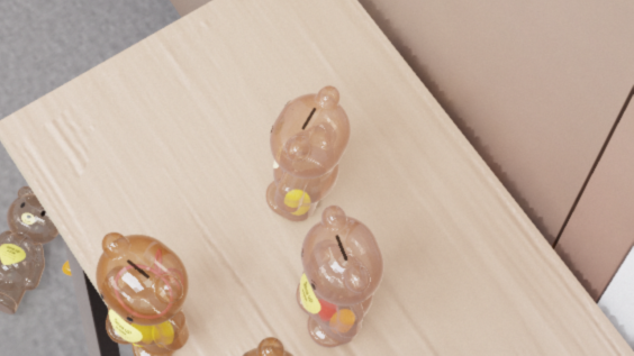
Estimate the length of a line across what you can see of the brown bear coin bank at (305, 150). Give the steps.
Real size: about 6.8 cm
Endpoints: (269, 139), (339, 162)
Size in pixels = sqrt((339 - 269)^2 + (162 - 139)^2) = 74 px
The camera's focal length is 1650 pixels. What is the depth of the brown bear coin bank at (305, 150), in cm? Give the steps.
Depth = focal length * real size / size in pixels = 1650 * 6.8 / 74 = 151.6 cm
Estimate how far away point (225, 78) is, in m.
1.728
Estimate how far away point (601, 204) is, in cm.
152.7
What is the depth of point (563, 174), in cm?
157.6
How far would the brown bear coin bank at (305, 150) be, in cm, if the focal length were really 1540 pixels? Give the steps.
Depth = focal length * real size / size in pixels = 1540 * 6.8 / 74 = 141.5 cm
